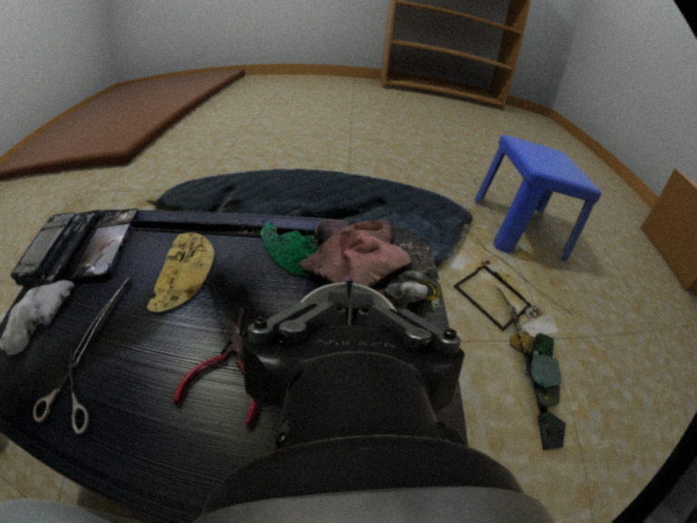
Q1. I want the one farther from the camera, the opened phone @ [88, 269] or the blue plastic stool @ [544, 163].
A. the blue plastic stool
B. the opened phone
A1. A

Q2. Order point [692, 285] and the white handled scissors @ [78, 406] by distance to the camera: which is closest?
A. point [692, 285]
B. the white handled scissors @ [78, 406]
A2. B

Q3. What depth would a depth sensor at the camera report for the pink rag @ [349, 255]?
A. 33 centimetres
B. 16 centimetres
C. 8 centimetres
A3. A

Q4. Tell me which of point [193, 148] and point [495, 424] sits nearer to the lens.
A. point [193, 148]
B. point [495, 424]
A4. B

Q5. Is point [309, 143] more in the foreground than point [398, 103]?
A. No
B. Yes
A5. B

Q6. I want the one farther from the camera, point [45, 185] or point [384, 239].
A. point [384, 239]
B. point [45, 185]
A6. B

